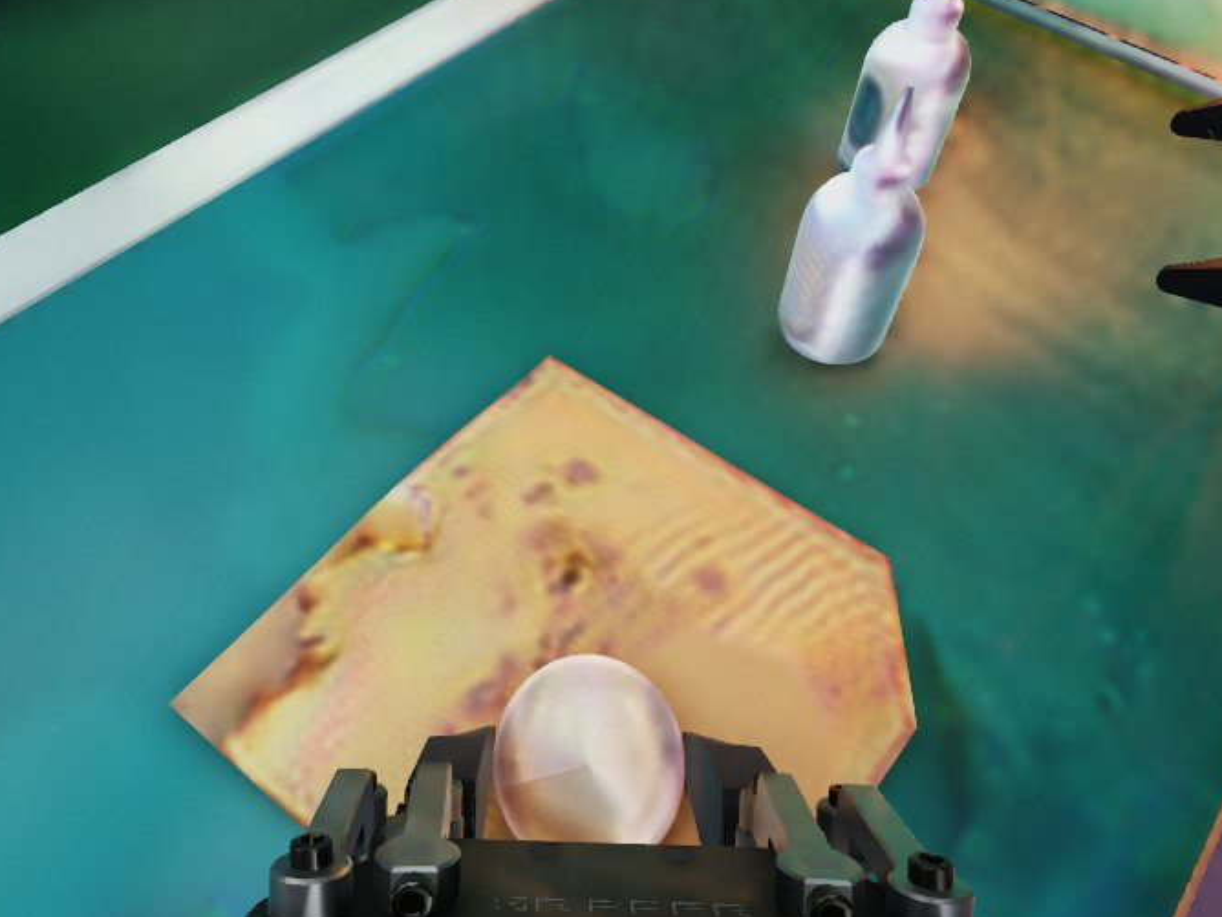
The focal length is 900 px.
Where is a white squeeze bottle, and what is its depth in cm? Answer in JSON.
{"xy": [853, 277], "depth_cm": 28.8}
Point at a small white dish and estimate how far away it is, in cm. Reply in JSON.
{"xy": [568, 747], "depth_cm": 22.5}
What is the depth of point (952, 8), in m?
0.32
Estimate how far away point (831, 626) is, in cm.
26.3
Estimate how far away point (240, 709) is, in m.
0.25
